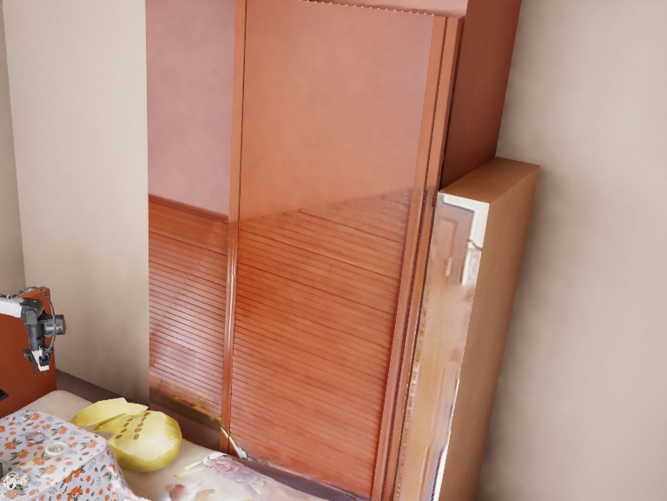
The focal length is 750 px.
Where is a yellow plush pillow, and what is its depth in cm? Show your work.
Position in the image: (148, 450)
Edges: (100, 400), (169, 463)
Size in the image = sqrt((169 - 100)**2 + (463 - 400)**2) = 93 px
True size ~ 37.1 cm
Depth = focal length * true size / size in the image = 750 * 37.1 / 93 = 299.2 cm
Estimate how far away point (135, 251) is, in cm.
395.5
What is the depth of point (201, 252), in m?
2.94
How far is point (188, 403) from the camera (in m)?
3.23
